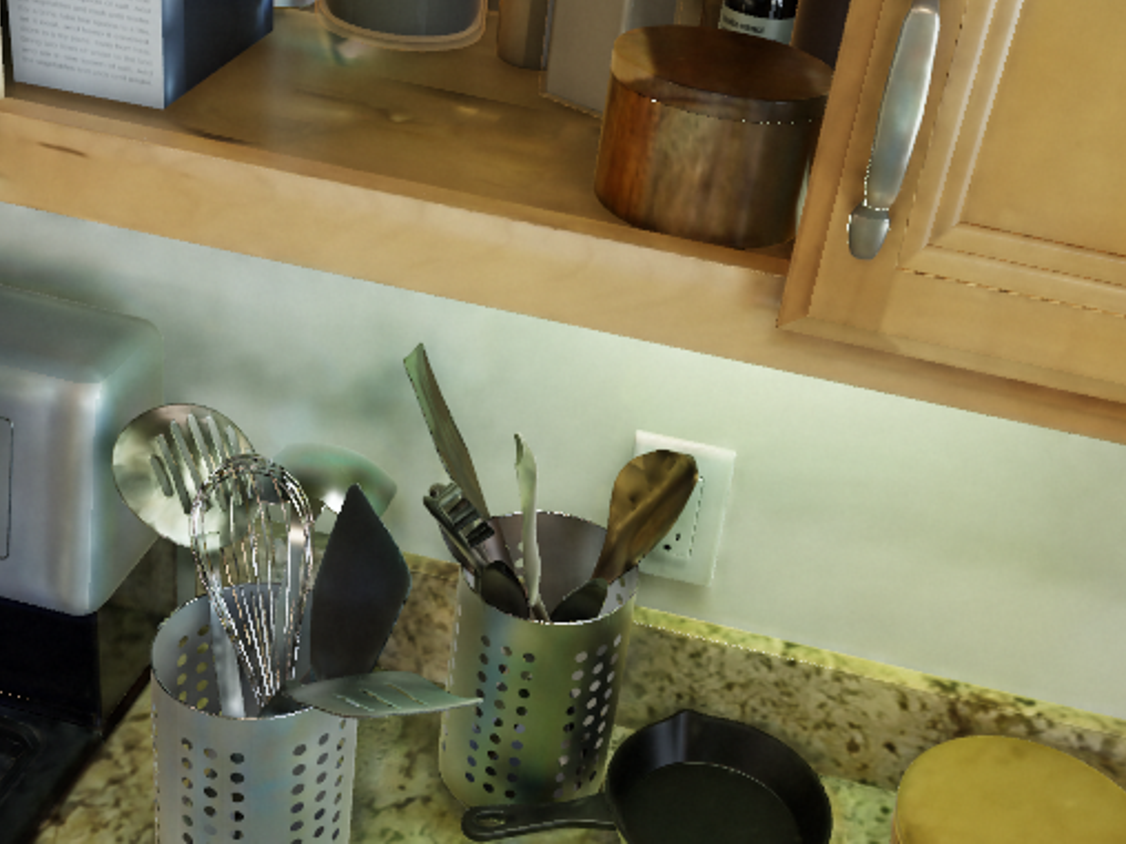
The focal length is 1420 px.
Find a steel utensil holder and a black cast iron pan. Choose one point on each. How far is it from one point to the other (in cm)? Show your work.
Steel utensil holder: pixel (524, 767), depth ≈ 93.4 cm
Black cast iron pan: pixel (708, 760), depth ≈ 103.5 cm
Offset across the image ≈ 13.0 cm
Depth offset = 103.5 - 93.4 = 10.1 cm
Distance = sqrt(offset across the image^2 + depth offset^2) = sqrt(13.0^2 + 10.1^2) = 16.5 cm
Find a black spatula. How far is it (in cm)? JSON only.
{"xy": [353, 592], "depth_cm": 77.2}
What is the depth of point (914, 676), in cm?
100.3
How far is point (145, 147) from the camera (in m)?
0.585
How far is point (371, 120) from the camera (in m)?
0.654
